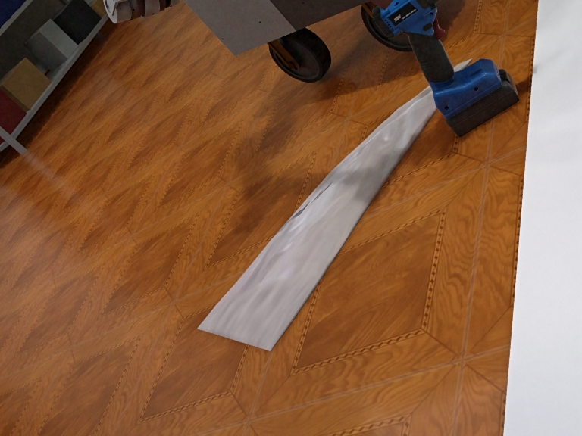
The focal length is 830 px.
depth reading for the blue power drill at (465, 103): 1.43 m
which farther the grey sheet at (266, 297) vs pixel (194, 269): pixel (194, 269)
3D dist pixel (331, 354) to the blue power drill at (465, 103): 0.50 m
